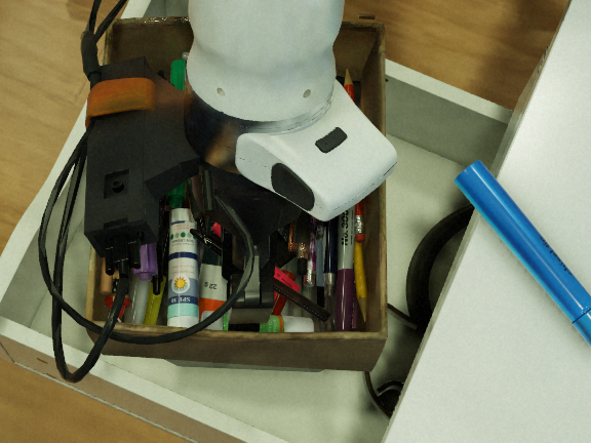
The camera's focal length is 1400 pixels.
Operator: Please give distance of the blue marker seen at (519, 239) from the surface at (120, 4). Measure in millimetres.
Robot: 341 millimetres.
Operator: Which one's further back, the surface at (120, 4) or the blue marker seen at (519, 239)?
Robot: The surface at (120, 4).
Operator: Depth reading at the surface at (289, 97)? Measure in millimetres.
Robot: 785 millimetres.
